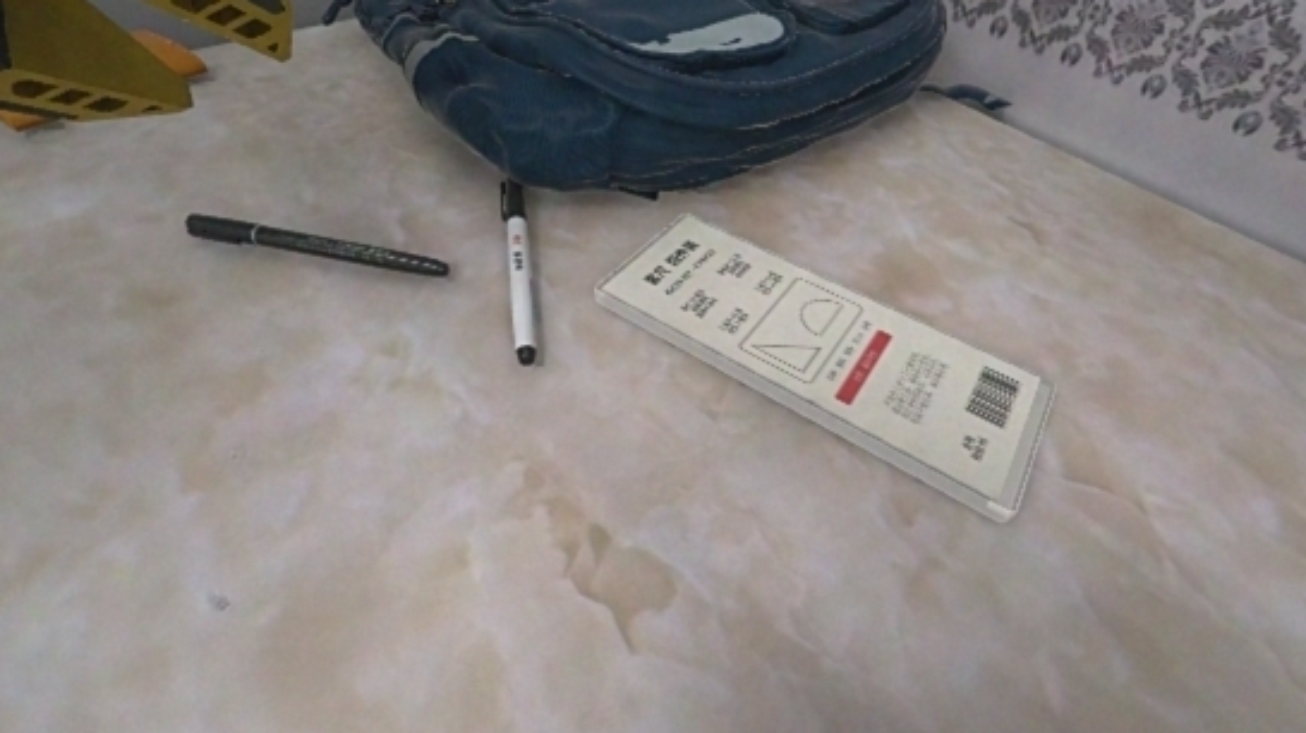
I'd like the distance from the camera to the dark blue backpack @ 557,32. Roughly is fine. Answer: 0.30 m
What does the white packet @ 938,396 measure lengthwise? Roughly is fine. Answer: 0.20 m
For this image, determine the depth of the white pen @ 528,348. Roughly is fine. Answer: 0.25 m
Please tell me the depth of the black pen @ 415,264 as seen from the camera. Roughly is fine. Answer: 0.28 m
